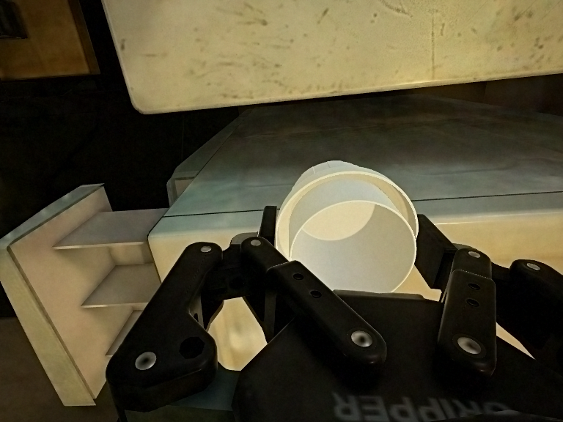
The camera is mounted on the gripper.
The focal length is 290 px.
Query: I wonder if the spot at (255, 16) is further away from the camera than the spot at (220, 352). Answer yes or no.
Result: No
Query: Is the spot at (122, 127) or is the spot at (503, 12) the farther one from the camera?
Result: The spot at (122, 127)
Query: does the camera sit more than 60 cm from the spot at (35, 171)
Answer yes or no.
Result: Yes
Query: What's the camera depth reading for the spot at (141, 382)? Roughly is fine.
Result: About 6 cm
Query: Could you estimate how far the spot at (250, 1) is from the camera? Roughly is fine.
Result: About 24 cm
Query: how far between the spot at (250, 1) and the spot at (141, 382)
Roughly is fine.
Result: About 28 cm
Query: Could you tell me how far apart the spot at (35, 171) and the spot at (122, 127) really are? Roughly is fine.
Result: About 52 cm
